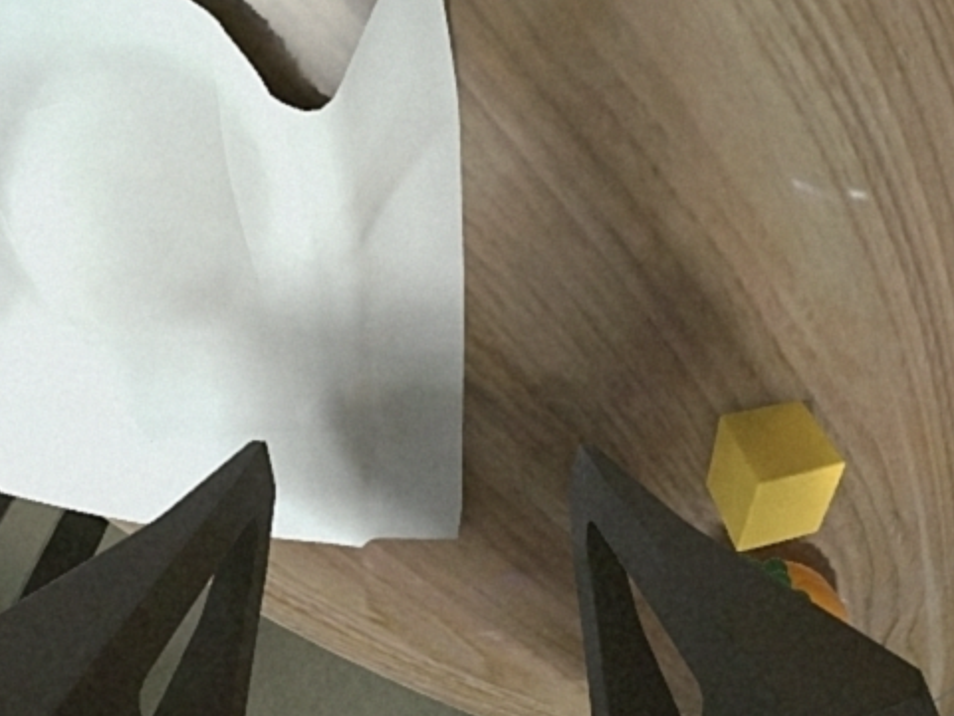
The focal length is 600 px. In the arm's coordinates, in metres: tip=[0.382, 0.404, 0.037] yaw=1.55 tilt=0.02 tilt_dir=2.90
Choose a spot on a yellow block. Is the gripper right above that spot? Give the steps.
Yellow block: at (758, 449)
Where the gripper would land: (422, 381)
Gap right in the picture ≈ 0.084 m
Gap up in the picture ≈ -0.010 m
Picture right, in the arm's axes = (cos(yaw), sin(yaw)) = (cos(1.55), sin(1.55)) = (0.021, 1.000)
Picture up, in the arm's axes = (-sin(yaw), cos(yaw)) = (-1.000, 0.021)
Move = gap right × picture right + gap up × picture up = 0.084 × (0.021, 1.000) + (-0.010) × (-1.000, 0.021) = (0.012, 0.084) m
Goal = tip + move = (0.382, 0.404) + (0.012, 0.084) = (0.394, 0.488) m
Distance to move = √(0.012² + 0.084²) = 0.085 m
Lined up (within 0.02 m)? 0.085 ≥ 0.02, so no
